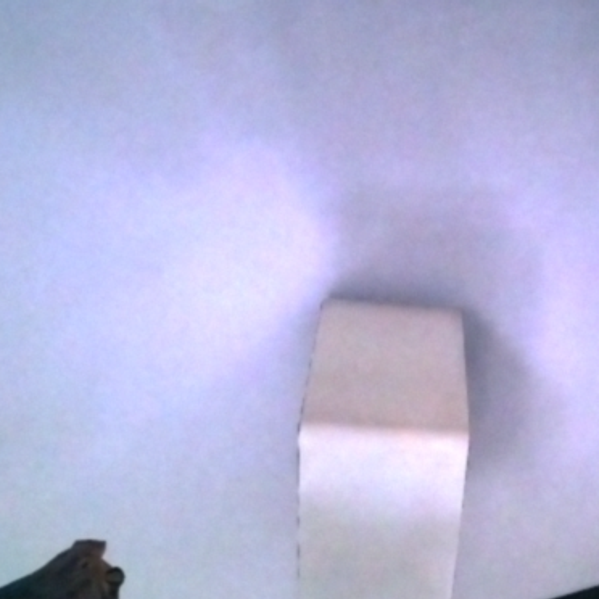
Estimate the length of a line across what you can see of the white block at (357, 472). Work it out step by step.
Real size ~ 2.1 cm
Edges: (298, 470), (466, 478)
Size in the image = sqrt((466 - 298)**2 + (478 - 470)**2) = 168 px
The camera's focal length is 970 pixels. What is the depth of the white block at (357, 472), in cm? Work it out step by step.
Distance from the camera = focal length * real size / size in the image = 970 * 2.1 / 168 = 12.1 cm
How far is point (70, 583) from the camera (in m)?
0.084
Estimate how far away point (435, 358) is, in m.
0.132
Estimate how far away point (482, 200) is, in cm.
14.1
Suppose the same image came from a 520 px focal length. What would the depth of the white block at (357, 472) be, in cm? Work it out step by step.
Distance from the camera = focal length * real size / size in the image = 520 * 2.1 / 168 = 6.5 cm
